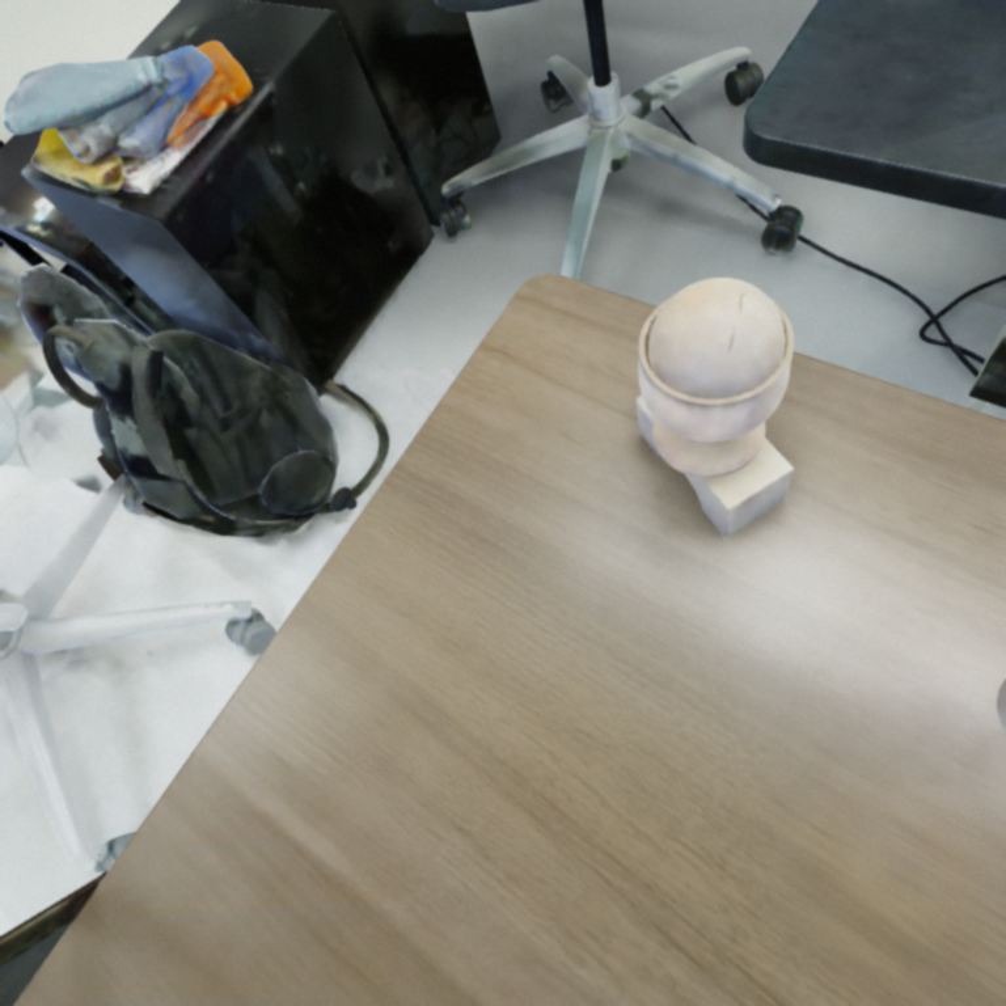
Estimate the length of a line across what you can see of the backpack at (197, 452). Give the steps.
Real span ≈ 31.3 cm
Endpoints: (176, 522), (230, 348)
Span in pixels = sqrt((230 - 176)^2 + (522 - 348)^2) = 182 px
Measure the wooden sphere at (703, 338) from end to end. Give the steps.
Real span ≈ 4.0 cm
Endpoints: (649, 338), (785, 338)
Span in pixels = 785 - 649 = 136 px
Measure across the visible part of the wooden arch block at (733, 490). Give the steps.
Real span ≈ 3.8 cm
Endpoints: (702, 507), (789, 463)
Span in pixels = sqrt((789 - 702)^2 + (507 - 463)^2) = 97 px
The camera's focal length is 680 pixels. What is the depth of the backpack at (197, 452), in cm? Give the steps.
Depth = focal length * real span / span in pixels = 680 * 31.3 / 182 = 116.9 cm
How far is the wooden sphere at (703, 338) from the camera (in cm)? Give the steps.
Depth = focal length * real span / span in pixels = 680 * 4.0 / 136 = 20.0 cm
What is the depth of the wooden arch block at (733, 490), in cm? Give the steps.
Depth = focal length * real span / span in pixels = 680 * 3.8 / 97 = 26.6 cm
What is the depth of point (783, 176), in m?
1.229
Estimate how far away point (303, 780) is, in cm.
27.8
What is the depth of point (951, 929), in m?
0.211
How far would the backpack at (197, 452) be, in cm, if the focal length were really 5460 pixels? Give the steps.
Depth = focal length * real span / span in pixels = 5460 * 31.3 / 182 = 939.0 cm
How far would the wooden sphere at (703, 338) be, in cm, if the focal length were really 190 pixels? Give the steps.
Depth = focal length * real span / span in pixels = 190 * 4.0 / 136 = 5.6 cm
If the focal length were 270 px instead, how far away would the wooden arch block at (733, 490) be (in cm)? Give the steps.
Depth = focal length * real span / span in pixels = 270 * 3.8 / 97 = 10.6 cm
